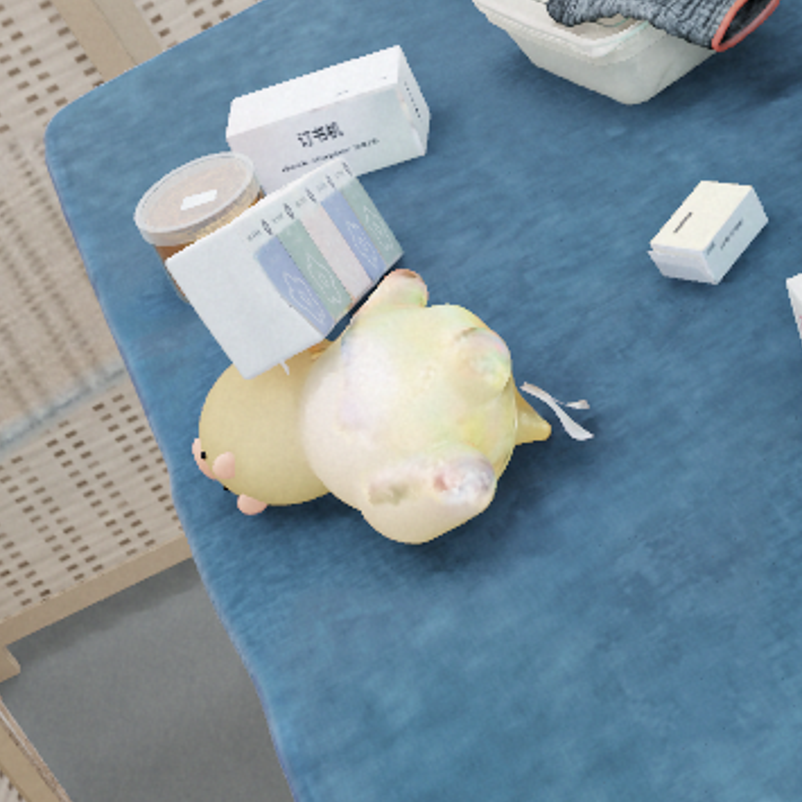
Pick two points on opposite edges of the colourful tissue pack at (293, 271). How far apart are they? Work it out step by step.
Actual size ≈ 7.7 cm
Edges: (252, 208), (331, 329)
Size in pixels = √((331 − 252)² + (329 − 208)²) = 145 px
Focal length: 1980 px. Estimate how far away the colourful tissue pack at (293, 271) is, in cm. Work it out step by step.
Depth = focal length × actual size / size in pixels = 1980 × 7.7 / 145 = 105.1 cm
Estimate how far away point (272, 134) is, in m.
1.347
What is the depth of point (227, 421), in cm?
106.7
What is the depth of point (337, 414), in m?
1.001
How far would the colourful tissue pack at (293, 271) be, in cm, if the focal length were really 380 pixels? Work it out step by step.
Depth = focal length × actual size / size in pixels = 380 × 7.7 / 145 = 20.2 cm
